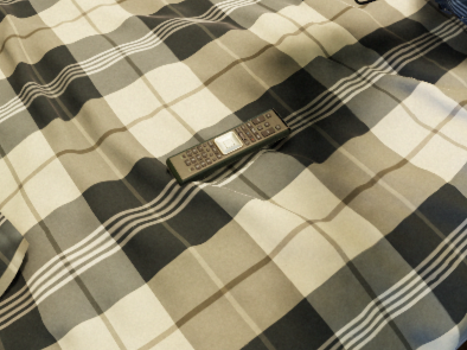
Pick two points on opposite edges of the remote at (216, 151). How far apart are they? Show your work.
Actual size ≈ 18.6 cm
Edges: (171, 174), (283, 119)
Size in the image = √((283 - 171)² + (174 - 119)²) = 125 px
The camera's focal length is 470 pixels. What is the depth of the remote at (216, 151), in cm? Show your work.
Distance = focal length · actual size / size in the image = 470 · 18.6 / 125 = 69.9 cm
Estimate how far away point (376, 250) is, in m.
0.591
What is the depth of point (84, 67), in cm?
81.7
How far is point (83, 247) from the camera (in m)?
0.627
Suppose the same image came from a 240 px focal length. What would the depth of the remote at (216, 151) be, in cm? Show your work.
Distance = focal length · actual size / size in the image = 240 · 18.6 / 125 = 35.7 cm
